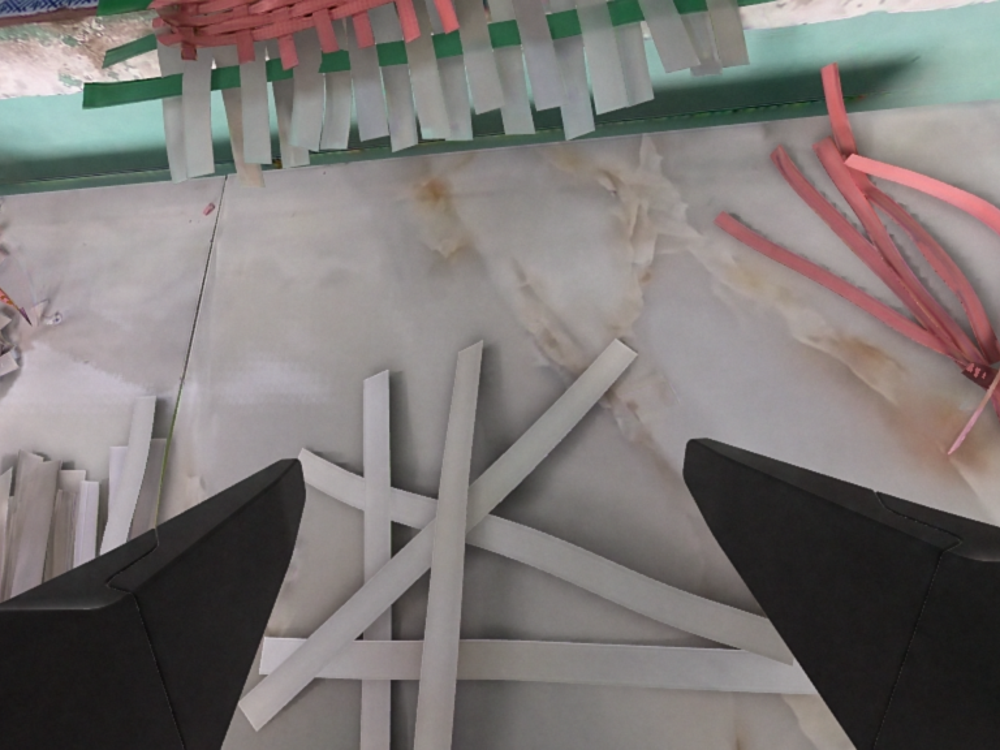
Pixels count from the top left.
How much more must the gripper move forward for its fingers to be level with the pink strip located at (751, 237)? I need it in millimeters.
242 millimeters ahead.
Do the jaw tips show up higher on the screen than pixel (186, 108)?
No.
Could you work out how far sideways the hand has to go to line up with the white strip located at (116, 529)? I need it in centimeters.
About 23.2 centimeters to the left, I think.
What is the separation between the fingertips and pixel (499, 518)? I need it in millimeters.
The gap is 193 millimeters.
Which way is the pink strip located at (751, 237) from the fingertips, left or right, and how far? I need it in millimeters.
It's 204 millimeters to the right.
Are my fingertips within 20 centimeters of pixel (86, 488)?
No
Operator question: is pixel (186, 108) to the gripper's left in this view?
Yes
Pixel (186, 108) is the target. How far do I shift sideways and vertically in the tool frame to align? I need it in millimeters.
Shift 165 millimeters to the left and 115 millimeters up.
